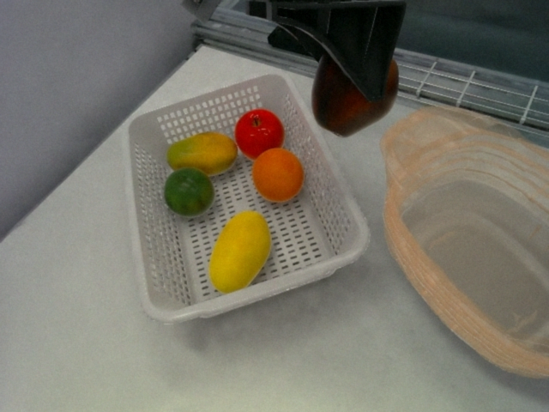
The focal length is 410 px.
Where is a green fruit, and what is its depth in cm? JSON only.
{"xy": [196, 185], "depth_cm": 57.2}
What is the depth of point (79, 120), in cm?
77.9
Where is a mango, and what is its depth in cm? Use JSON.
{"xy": [196, 153], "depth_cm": 61.0}
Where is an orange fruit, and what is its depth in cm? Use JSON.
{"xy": [274, 175], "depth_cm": 55.9}
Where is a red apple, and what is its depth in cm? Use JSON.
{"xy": [256, 136], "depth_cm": 60.4}
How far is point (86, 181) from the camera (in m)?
0.705
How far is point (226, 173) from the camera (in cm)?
65.9
